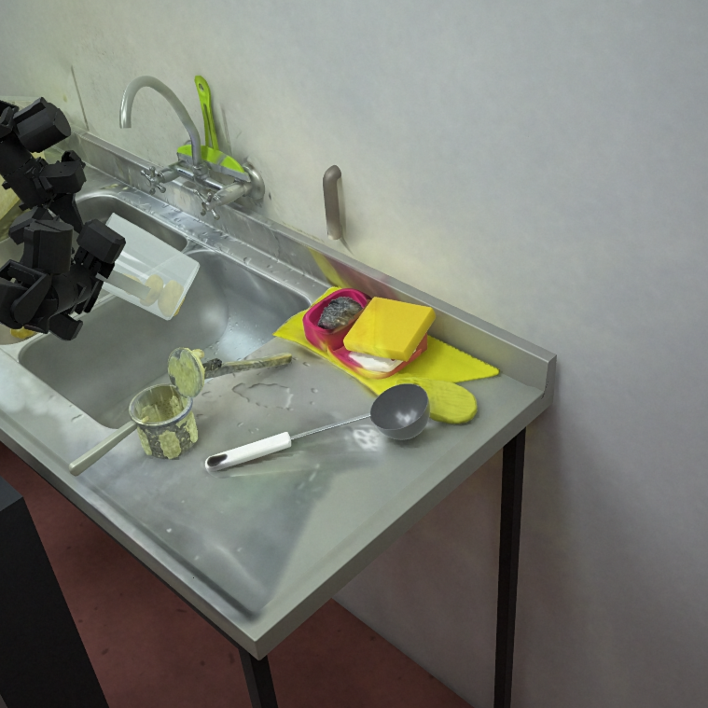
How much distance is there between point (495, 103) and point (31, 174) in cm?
72.2

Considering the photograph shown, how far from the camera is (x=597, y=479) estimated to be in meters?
1.475

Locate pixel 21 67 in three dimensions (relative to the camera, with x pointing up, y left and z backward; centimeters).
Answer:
(62.1, 72.0, -216.0)

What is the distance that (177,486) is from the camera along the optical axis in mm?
1341

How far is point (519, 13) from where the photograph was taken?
115.7cm

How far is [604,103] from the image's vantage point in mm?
1134

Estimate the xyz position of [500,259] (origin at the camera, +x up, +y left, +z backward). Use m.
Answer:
(0.131, -0.204, -1.387)

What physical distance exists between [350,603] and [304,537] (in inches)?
45.18

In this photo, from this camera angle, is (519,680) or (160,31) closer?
(160,31)

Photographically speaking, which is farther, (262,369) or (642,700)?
(642,700)

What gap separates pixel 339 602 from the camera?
238.5 centimetres

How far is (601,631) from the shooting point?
166.5cm

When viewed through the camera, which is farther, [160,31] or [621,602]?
[160,31]

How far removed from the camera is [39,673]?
1526 mm

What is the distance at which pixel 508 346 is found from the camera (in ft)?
4.706

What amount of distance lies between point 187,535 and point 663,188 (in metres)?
0.717

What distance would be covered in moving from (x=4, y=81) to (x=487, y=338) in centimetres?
140.6

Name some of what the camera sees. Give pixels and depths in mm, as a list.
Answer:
- metal potato ricer (170, 425): 1339 mm
- green long-handled utensil (230, 169): 1720 mm
- yellow sponge (395, 327): 1473 mm
- grey utensil (407, 405): 1397 mm
- chrome double tap (234, 190): 1698 mm
